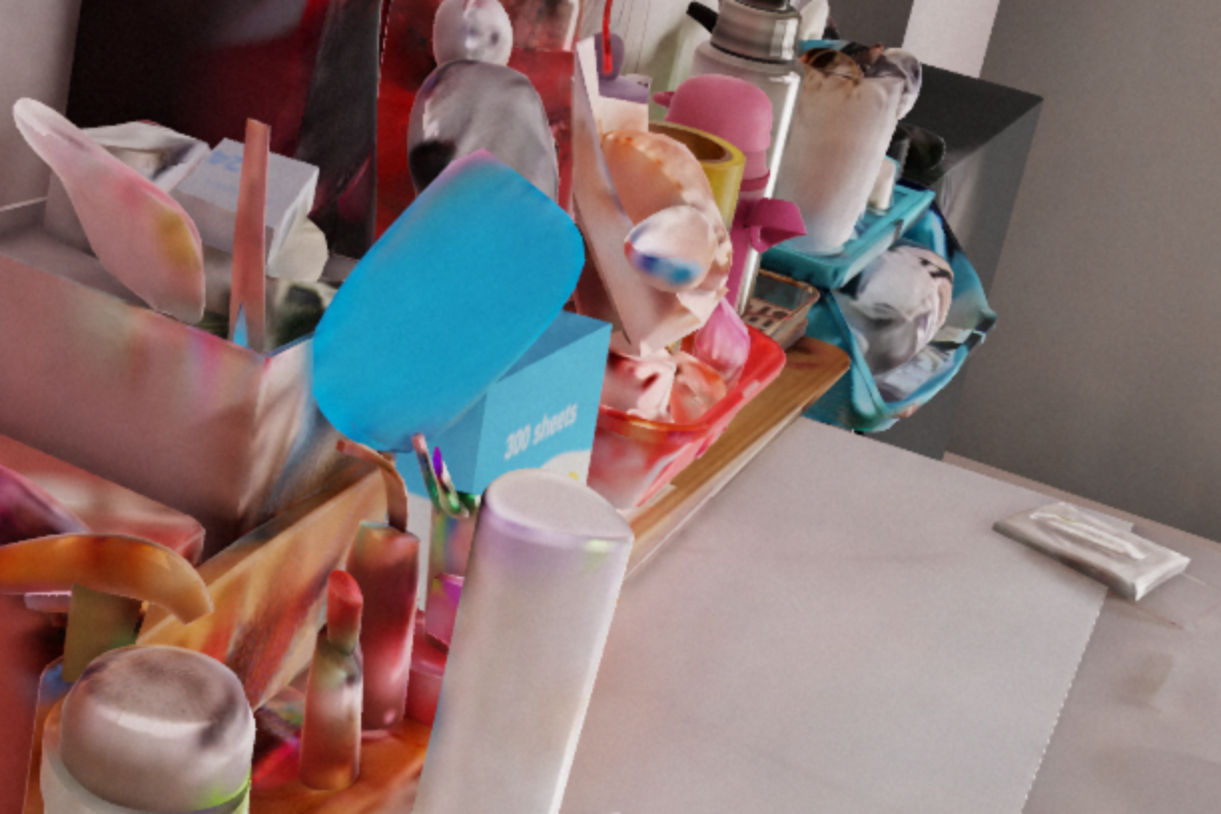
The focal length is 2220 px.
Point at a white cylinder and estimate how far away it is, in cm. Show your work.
Pixel: (567, 545)
Edges: (445, 671), (588, 703)
Span in pixels = √((588 - 445)² + (703 - 671)²) = 147 px
Real span ≈ 6.0 cm
Distance = focal length · real span / span in pixels = 2220 · 6.0 / 147 = 90.6 cm
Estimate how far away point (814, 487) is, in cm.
153.8
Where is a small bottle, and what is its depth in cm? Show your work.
Pixel: (338, 747)
Edges: (327, 789), (340, 570)
Span in pixels = √((340 - 327)² + (789 - 570)²) = 219 px
Real span ≈ 10.0 cm
Distance = focal length · real span / span in pixels = 2220 · 10.0 / 219 = 101.4 cm
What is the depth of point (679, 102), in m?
1.600
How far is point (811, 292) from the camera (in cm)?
179.7
